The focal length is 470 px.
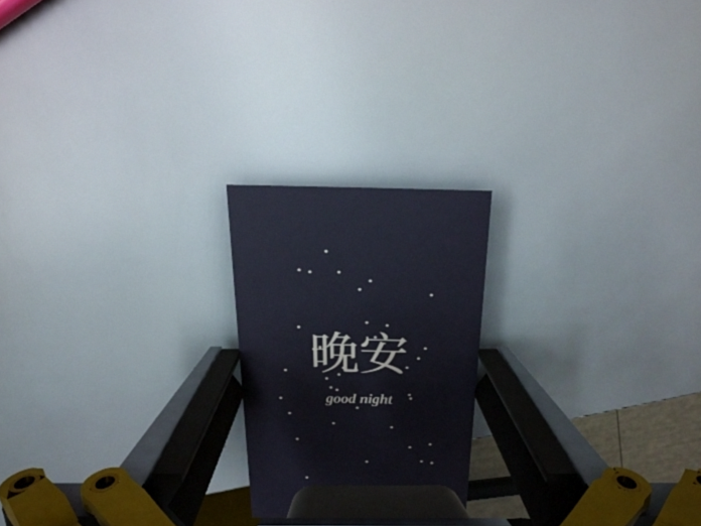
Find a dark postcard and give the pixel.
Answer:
(390,319)

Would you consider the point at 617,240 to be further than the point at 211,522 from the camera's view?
No

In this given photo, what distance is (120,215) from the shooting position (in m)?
0.18

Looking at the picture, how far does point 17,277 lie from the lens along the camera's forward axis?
0.627ft

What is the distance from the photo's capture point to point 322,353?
182 mm

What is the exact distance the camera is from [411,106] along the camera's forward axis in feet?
0.57

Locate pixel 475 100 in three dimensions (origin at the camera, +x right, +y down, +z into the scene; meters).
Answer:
(0.046, -0.060, 0.173)

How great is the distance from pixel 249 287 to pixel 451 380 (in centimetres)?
8.6

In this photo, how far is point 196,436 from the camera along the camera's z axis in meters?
0.13

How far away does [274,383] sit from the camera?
18.5cm

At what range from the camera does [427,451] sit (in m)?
0.20

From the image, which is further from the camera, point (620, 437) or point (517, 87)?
point (620, 437)

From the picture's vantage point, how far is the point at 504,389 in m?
0.15

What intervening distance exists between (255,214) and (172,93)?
5.5 centimetres

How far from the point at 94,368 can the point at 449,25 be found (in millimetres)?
199

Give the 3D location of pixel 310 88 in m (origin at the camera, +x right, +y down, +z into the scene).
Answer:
(-0.015, -0.064, 0.171)

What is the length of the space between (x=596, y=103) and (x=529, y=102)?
2.5cm

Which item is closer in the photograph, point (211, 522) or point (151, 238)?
point (151, 238)
